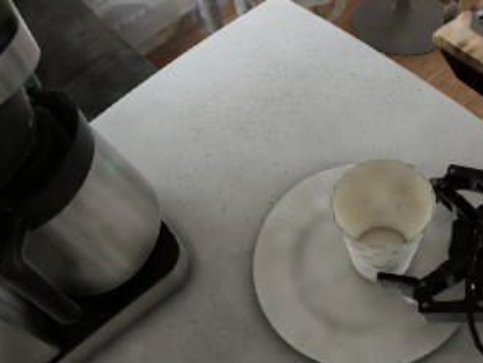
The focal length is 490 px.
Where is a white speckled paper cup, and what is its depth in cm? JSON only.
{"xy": [397, 209], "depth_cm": 47.5}
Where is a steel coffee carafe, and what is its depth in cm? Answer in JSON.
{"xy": [64, 189], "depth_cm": 35.5}
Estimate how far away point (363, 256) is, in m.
0.425
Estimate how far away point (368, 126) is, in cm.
58.2
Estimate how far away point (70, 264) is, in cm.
41.2
